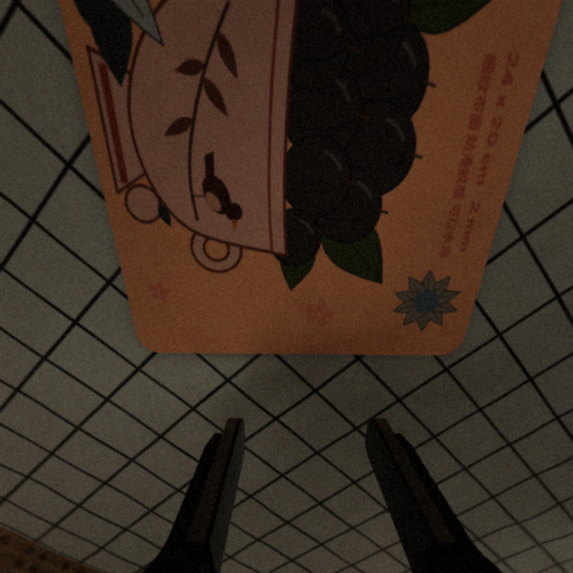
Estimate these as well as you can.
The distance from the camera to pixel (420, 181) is 0.088 meters.
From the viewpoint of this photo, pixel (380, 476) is 0.075 meters away.
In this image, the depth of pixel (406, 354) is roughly 0.113 meters.
